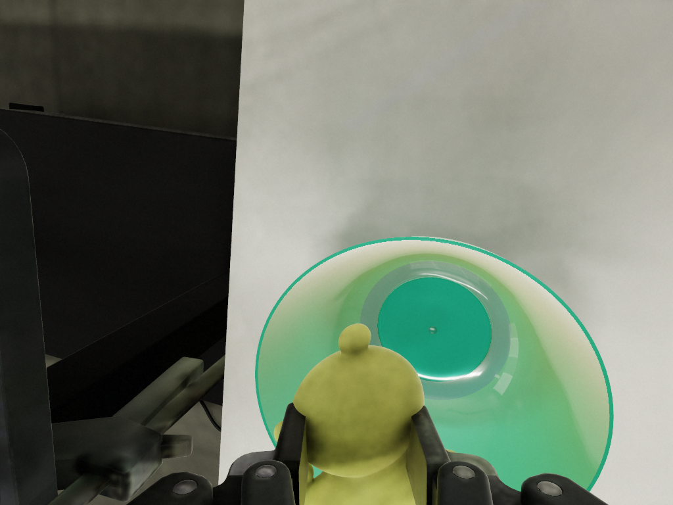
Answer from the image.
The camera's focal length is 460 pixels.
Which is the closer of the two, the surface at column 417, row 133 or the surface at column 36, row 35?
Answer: the surface at column 417, row 133
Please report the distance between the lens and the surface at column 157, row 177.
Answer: 84.4 cm
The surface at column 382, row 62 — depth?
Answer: 24.8 cm
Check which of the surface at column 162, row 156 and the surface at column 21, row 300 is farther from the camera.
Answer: the surface at column 162, row 156
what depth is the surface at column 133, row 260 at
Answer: 90.5 cm
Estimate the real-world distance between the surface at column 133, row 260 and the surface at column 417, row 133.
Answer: 79.6 cm
